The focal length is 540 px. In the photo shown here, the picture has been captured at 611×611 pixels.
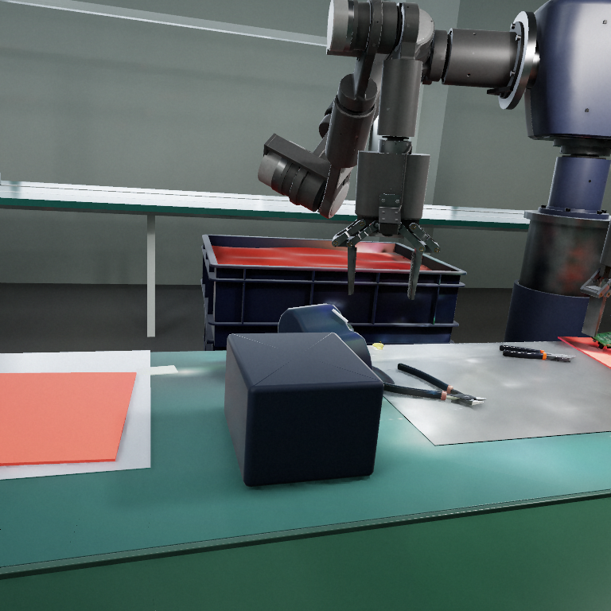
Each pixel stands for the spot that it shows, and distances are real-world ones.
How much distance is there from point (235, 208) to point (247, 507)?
2.30 m

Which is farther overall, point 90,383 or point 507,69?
point 507,69

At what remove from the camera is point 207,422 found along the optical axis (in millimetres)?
543

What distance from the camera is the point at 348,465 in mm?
457

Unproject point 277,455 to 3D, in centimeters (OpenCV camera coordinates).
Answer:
(-2.3, 12.1, 43.6)

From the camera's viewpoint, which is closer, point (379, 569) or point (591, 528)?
point (379, 569)

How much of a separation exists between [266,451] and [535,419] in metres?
0.33

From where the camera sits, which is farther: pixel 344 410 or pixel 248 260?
pixel 248 260

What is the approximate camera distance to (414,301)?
3.141 ft

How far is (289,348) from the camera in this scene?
0.51 meters

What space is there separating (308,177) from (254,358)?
495 mm

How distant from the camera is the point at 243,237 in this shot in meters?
1.17

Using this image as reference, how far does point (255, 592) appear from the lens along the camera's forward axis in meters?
0.34

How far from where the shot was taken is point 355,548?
1.275ft

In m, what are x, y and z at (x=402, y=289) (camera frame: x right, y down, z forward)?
(0.169, -0.029, 0.946)

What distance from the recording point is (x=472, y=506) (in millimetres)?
441

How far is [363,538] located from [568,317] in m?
0.86
